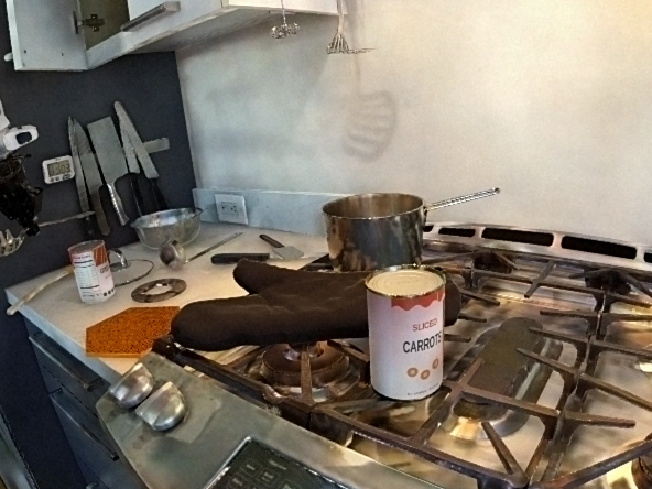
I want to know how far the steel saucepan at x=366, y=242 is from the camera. around 70.9cm
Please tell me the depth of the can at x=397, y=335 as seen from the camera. around 41.8cm
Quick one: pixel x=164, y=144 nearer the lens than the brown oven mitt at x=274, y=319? no
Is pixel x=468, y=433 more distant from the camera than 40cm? yes
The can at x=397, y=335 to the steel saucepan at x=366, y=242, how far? around 30.2cm
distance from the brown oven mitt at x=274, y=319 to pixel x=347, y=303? around 8.9cm
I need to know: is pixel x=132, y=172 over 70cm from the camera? yes
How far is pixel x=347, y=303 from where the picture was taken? around 57.3cm
